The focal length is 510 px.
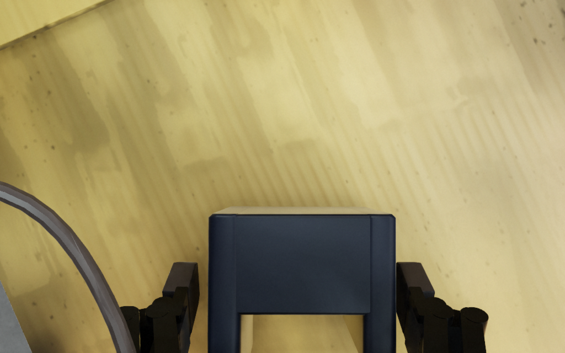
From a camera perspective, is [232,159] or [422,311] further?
[232,159]

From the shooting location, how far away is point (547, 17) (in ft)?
0.722

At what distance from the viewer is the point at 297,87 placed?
0.221 metres

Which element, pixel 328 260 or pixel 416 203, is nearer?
pixel 328 260

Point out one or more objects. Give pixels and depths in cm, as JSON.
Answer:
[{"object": "dark block", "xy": [250, 240], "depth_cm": 15.8}]

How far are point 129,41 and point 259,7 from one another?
0.192ft

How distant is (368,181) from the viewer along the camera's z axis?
0.721 ft

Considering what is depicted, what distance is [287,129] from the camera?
0.220 metres

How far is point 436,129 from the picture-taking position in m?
0.220

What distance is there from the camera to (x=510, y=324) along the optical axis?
218 millimetres

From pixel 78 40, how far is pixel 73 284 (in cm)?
10.7

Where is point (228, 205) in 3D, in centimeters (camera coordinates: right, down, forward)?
(-2.4, 1.3, 22.0)

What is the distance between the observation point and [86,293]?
0.722 feet

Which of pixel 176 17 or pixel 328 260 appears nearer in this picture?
pixel 328 260

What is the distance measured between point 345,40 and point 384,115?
0.121ft

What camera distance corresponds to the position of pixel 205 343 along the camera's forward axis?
0.219 m

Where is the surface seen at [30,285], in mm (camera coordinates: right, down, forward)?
(-109, 47, 220)

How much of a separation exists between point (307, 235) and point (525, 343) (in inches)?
4.94
